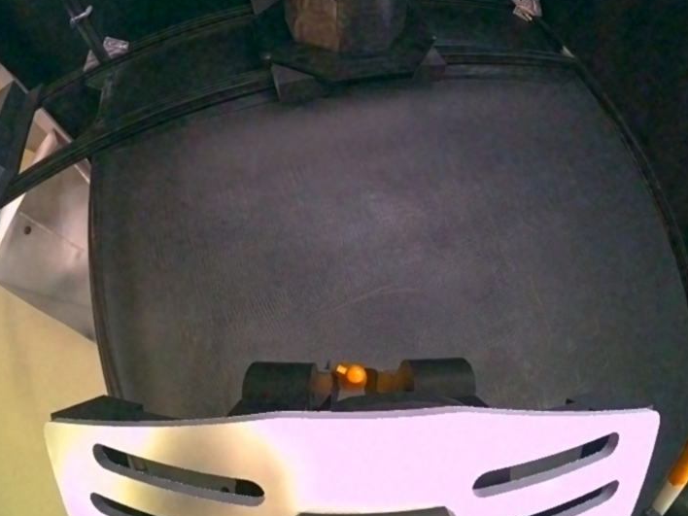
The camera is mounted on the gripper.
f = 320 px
less depth (the point at (251, 433) vs the point at (499, 207)): The point at (251, 433)
distance the point at (172, 353) to the point at (519, 471): 0.331 m
the point at (172, 353) range from camera: 0.228 m
depth at the point at (519, 471): 0.218 m
